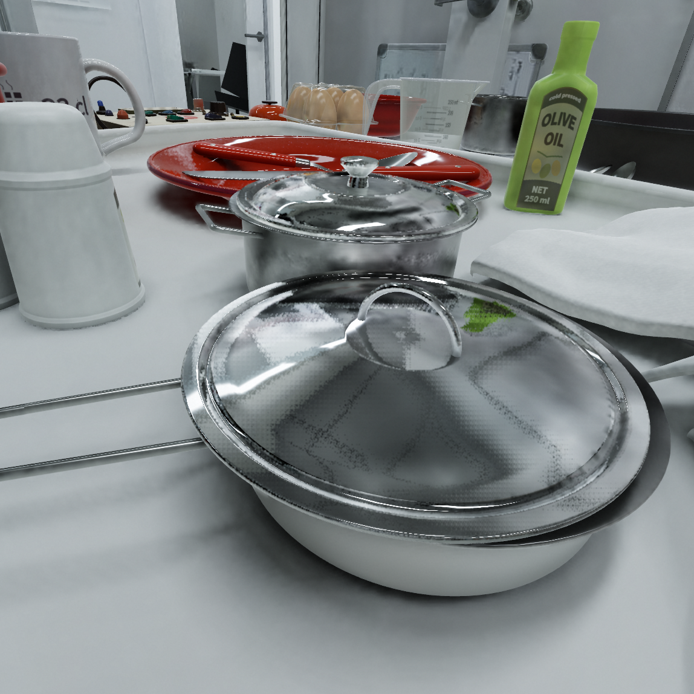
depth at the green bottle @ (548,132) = 0.305 m
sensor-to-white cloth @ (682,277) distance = 0.162 m
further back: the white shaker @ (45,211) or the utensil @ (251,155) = The utensil
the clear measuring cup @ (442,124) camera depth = 0.469 m
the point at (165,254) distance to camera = 0.226 m
